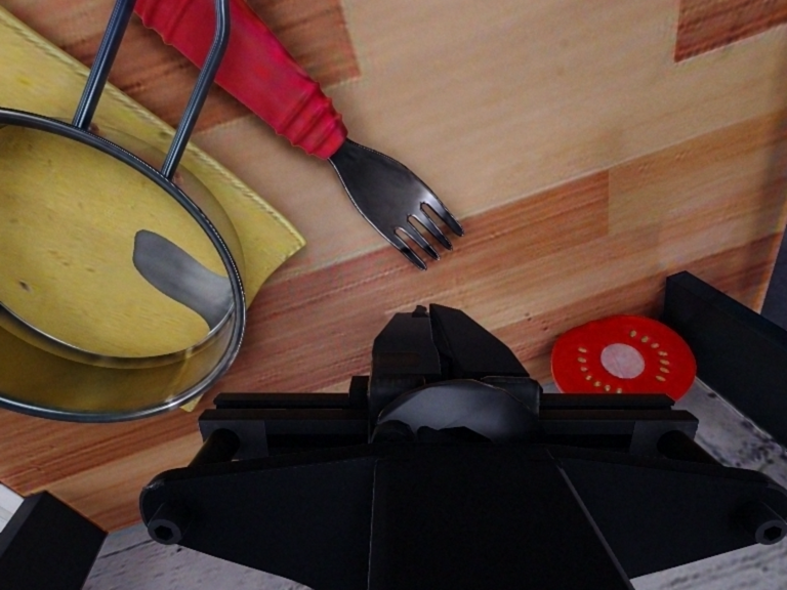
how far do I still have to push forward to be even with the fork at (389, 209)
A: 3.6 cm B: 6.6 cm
A: 3.6 cm

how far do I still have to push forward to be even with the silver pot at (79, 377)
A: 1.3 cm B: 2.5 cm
A: 1.3 cm

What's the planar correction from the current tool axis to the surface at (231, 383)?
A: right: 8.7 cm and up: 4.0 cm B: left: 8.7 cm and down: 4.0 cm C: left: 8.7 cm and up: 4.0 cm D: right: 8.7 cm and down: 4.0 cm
B: left: 8.7 cm and down: 4.0 cm

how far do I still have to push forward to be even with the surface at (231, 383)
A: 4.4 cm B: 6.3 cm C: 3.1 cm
A: 4.4 cm

